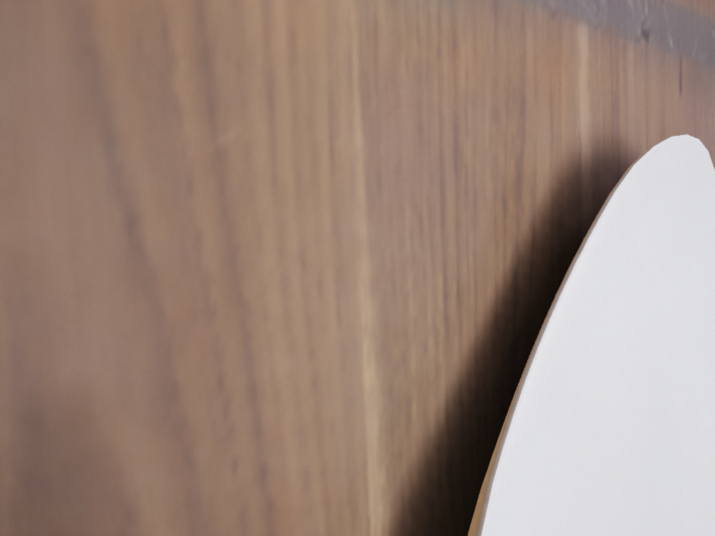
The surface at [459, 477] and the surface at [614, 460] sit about 8.6cm from each other.
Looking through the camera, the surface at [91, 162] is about 14.3cm away.
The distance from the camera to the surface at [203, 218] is 16.0cm.
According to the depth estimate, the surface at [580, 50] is 27.8cm from the camera.
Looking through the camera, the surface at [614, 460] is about 29.2cm away.
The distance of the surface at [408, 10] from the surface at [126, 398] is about 10.6cm.
